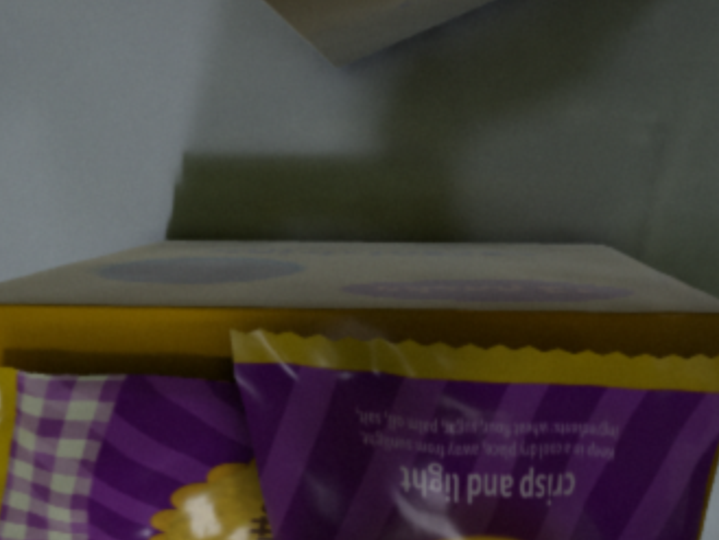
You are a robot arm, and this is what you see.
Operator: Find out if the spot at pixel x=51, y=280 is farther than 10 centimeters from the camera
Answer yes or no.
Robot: Yes
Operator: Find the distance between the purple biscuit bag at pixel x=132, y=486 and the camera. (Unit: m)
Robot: 0.121 meters
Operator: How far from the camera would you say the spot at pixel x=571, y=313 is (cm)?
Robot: 12.2 centimeters
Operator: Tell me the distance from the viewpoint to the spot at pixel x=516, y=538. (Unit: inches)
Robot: 3.6 inches
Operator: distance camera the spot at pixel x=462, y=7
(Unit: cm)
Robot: 22.5 centimeters
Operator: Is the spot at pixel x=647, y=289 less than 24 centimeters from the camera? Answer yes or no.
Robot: Yes
